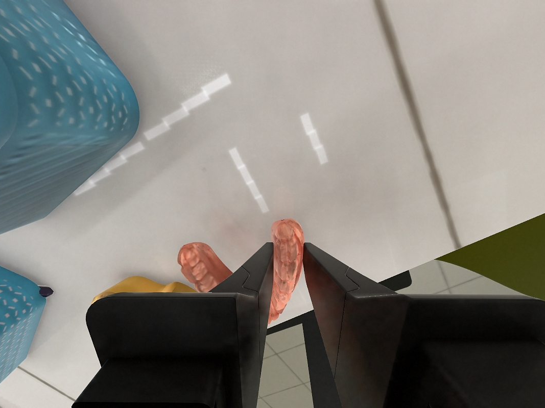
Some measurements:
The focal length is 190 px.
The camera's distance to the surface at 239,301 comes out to 3.7cm.
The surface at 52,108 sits 6.7cm from the camera.
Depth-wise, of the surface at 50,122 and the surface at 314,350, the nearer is the surface at 50,122.
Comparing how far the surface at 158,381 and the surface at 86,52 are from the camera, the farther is the surface at 86,52.
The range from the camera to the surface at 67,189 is 12.0cm.
